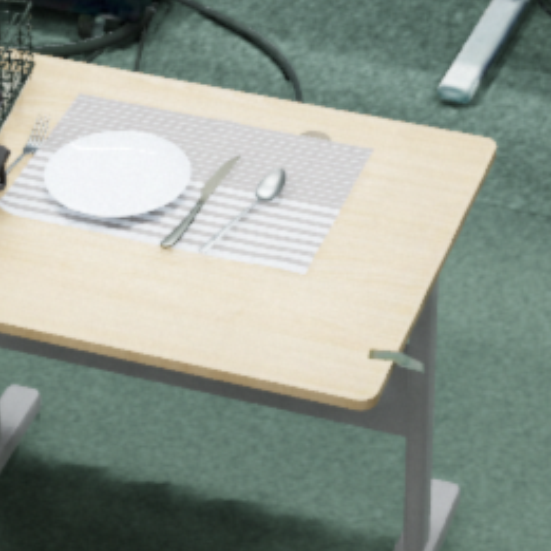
Q: How far away from the viewer does pixel (72, 89) sit?
A: The picture puts pixel (72, 89) at a depth of 3.78 meters.
Q: From the camera's point of view, is the white plate near (136, 188) more than 2 meters away?
A: yes
Q: How long would a straight line from the black wire basket near (15, 85) to the striped placemat near (332, 167) be?
A: The black wire basket near (15, 85) and the striped placemat near (332, 167) sit about 0.50 meters from each other.
Q: Depth reading at the striped placemat near (332, 167)?
A: In camera coordinates, the striped placemat near (332, 167) has a depth of 3.61 meters.
Q: How far away does pixel (51, 197) sit from the point where this was shot?
A: The distance from the camera to pixel (51, 197) is 3.56 meters.
